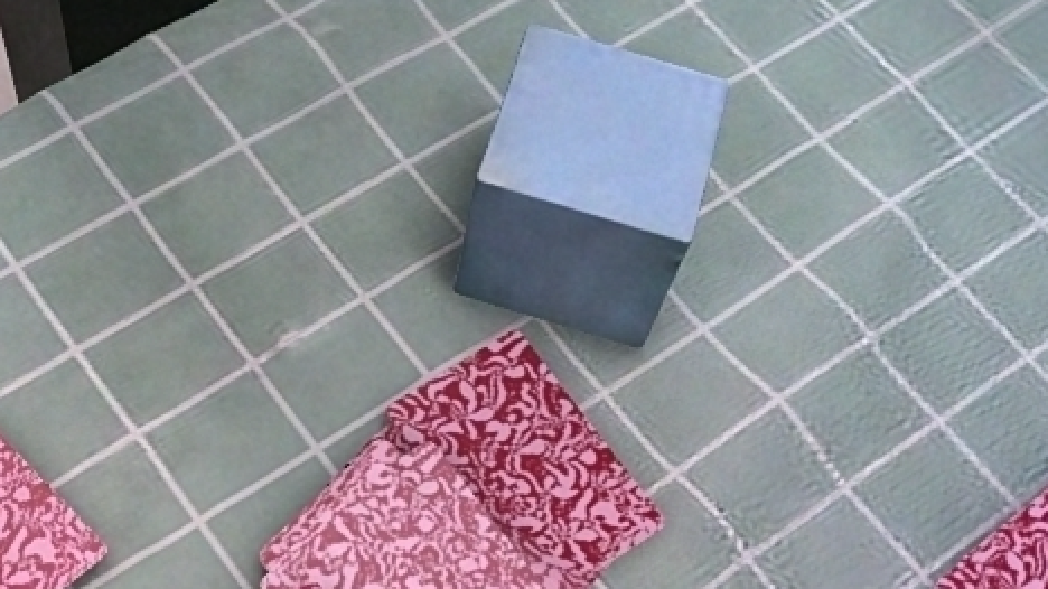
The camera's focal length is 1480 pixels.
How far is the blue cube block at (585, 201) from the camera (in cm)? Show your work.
True size ≈ 9.4 cm
Endpoints: (550, 322), (630, 51)
Apparent size = sqrt((630 - 550)^2 + (322 - 51)^2) = 283 px
Depth = focal length * true size / apparent size = 1480 * 9.4 / 283 = 49.2 cm
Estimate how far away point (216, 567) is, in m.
0.48
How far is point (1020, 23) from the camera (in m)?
0.60
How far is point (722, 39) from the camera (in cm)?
58.5
